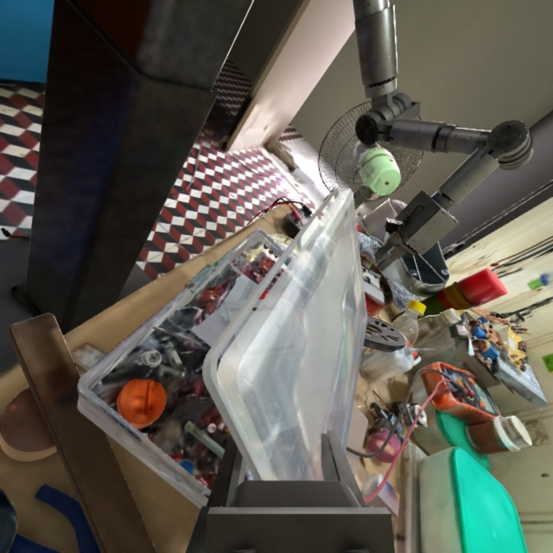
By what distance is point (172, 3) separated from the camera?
11.65 inches

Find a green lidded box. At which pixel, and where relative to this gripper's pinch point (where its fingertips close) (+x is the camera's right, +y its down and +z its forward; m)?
(431,491), offset (0.205, 0.209, 0.247)

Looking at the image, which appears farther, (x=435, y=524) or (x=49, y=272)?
(x=49, y=272)

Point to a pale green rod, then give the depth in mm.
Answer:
(197, 431), 188 mm

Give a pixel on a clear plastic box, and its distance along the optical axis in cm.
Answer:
(279,346), 11.3 cm

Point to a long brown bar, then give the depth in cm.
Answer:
[92, 479], 19.5 cm

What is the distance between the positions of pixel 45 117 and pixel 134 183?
149 millimetres

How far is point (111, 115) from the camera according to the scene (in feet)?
1.21

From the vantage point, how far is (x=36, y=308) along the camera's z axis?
73.7 centimetres

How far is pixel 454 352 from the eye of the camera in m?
0.57

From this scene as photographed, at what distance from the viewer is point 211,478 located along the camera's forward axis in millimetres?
181

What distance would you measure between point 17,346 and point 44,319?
2.3 cm

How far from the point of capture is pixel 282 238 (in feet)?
1.77

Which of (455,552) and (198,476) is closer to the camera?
(198,476)

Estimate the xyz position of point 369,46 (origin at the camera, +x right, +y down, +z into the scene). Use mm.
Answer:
(204, -505, 619)

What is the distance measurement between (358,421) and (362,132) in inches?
27.06

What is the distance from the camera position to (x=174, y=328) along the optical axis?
0.21m

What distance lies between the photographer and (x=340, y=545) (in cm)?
4.0

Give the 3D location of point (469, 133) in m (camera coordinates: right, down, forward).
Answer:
(0.376, -0.278, 0.549)

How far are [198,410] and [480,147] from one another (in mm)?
654

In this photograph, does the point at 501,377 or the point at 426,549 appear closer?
the point at 426,549
